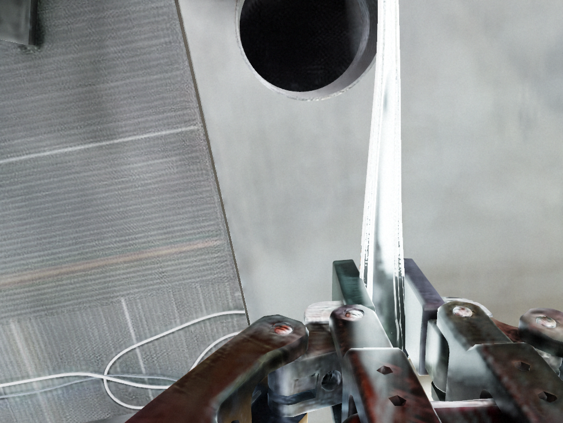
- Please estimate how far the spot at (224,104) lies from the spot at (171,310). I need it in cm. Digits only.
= 92.4
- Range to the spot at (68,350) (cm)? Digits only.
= 111.8
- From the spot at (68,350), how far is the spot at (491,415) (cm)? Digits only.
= 118.9
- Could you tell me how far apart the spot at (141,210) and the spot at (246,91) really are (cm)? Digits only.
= 83.1
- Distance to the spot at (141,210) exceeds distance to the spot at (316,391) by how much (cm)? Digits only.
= 91.1
